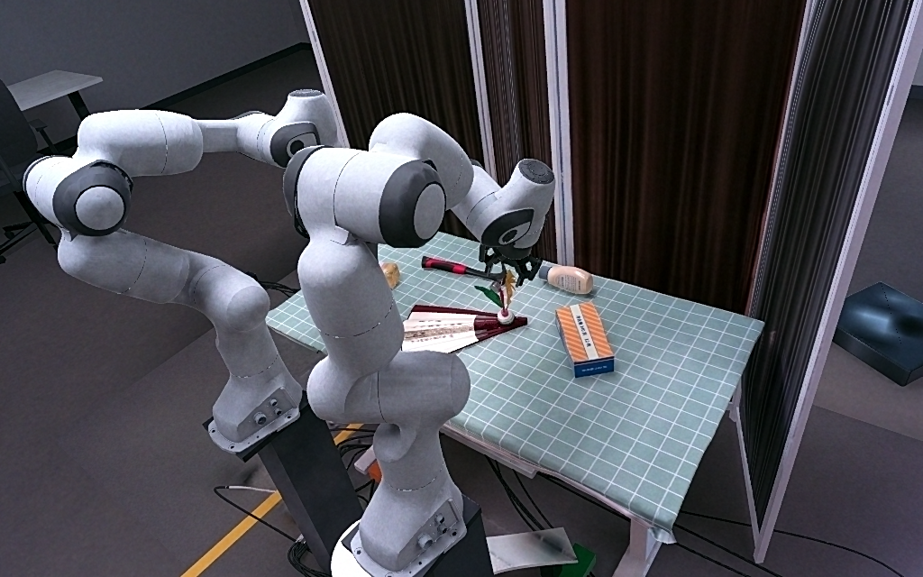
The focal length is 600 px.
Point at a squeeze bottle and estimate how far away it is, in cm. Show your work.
Location: (577, 280)
Endpoints: (548, 271), (593, 286)
Size in pixels = √((593 - 548)² + (286 - 271)²) = 47 px
Actual size ≈ 12.4 cm
Distance = focal length · actual size / size in pixels = 600 · 12.4 / 47 = 158.3 cm
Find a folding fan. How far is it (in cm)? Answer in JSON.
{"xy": [434, 328], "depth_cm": 152.6}
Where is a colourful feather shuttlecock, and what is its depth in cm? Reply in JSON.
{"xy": [507, 315], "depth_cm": 150.1}
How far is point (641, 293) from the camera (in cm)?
156.3
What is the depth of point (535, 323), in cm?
153.0
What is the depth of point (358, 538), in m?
1.101
